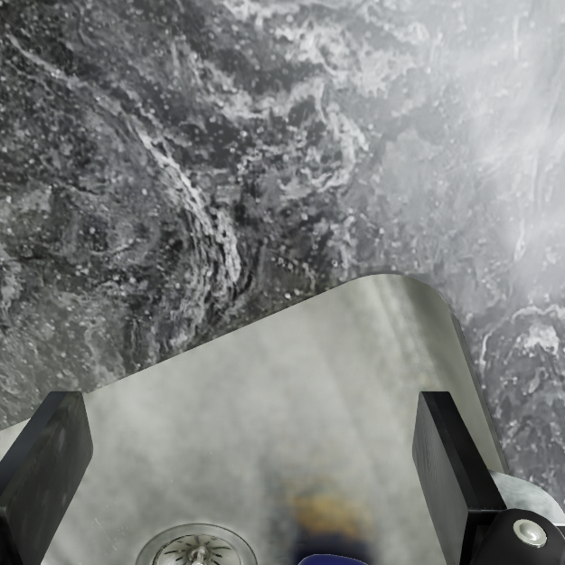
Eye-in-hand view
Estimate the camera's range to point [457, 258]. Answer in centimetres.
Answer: Roughly 23.0 cm.
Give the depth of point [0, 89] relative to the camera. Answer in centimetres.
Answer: Point [0, 89] sits about 19.6 cm away.
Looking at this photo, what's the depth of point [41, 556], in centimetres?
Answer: Its depth is about 10.2 cm.
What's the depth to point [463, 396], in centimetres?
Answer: Roughly 33.0 cm from the viewpoint.
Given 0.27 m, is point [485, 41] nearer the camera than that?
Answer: Yes
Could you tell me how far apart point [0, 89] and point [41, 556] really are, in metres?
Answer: Around 0.175 m, point to point.
